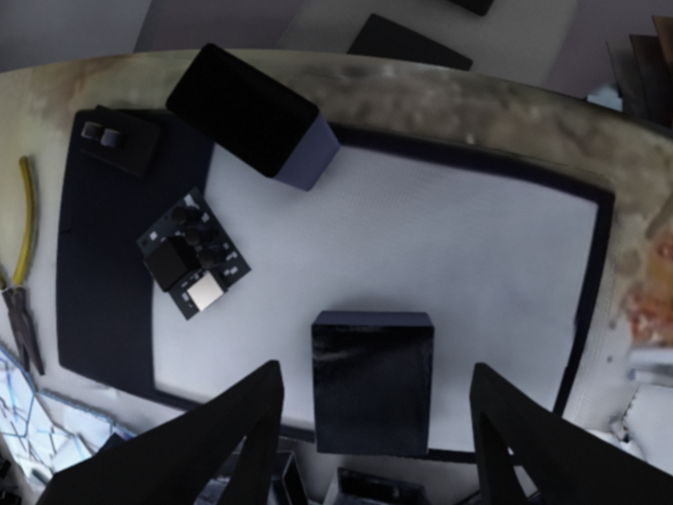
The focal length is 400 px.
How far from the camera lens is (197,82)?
0.11 meters

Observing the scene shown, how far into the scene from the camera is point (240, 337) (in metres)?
0.16

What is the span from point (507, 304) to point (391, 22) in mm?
626

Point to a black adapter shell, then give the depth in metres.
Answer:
(287, 157), 0.101 metres

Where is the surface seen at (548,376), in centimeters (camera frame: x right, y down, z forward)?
(8.9, 5.3, 14.7)

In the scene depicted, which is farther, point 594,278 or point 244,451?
point 594,278

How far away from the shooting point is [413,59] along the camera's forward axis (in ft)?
2.01

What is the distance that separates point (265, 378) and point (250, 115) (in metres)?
0.10

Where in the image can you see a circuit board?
(190, 244)

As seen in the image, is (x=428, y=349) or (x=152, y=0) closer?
(x=428, y=349)

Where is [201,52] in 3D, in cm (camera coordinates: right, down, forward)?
(-4.0, -5.7, 10.2)

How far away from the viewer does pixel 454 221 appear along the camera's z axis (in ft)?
0.48

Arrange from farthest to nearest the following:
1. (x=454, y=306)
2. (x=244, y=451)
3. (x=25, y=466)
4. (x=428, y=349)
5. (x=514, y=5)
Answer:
(x=514, y=5), (x=25, y=466), (x=454, y=306), (x=428, y=349), (x=244, y=451)

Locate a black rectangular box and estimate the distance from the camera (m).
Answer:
(357, 404), 0.133 m

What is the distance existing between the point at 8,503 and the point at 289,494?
0.24 m

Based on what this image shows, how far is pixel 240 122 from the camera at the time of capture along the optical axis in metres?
0.15

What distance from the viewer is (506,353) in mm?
148

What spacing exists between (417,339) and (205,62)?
0.11m

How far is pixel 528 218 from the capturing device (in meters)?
0.14

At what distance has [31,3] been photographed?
1.686 feet
